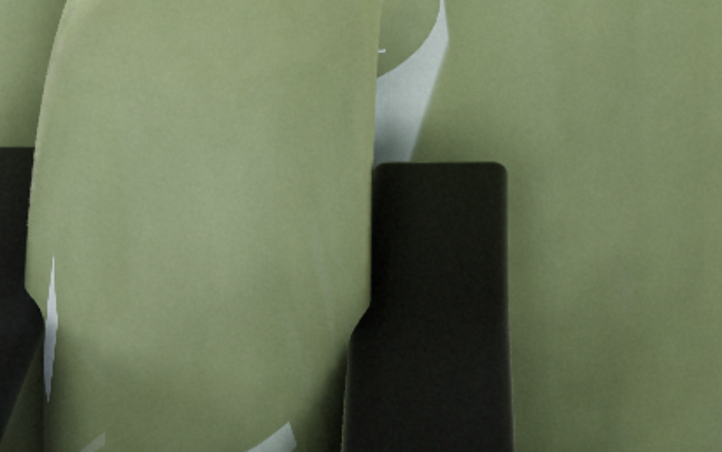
Along the optical axis, pixel (42, 39) is offset behind pixel (407, 207) by 1.0 inches.
From where the picture was taken, pixel (481, 130) is about 4.8 inches away.
Of pixel (603, 407) and pixel (49, 86), the one with the larger depth is pixel (603, 407).
Pixel (160, 130) has a depth from the camera of 3.5 inches.
Pixel (481, 130) and pixel (49, 86) are 1.4 inches apart.
